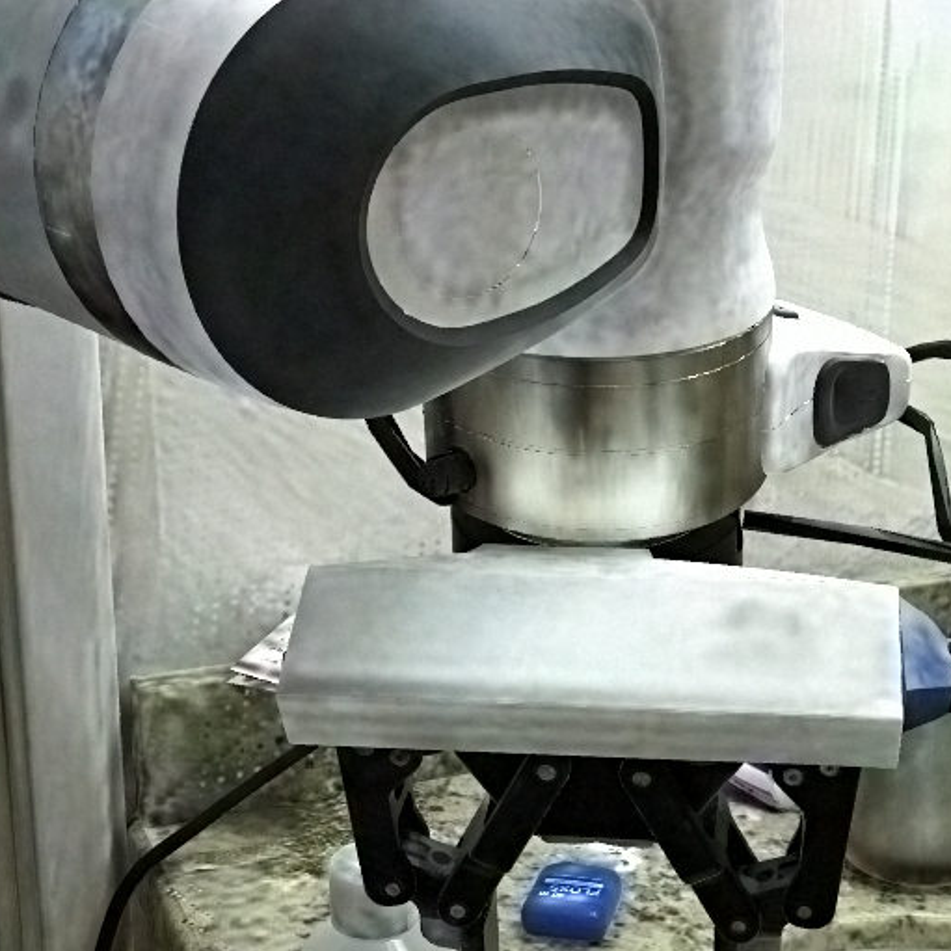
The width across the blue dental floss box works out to 4.4 centimeters.
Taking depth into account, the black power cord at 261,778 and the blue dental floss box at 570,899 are 17.6 centimeters apart.
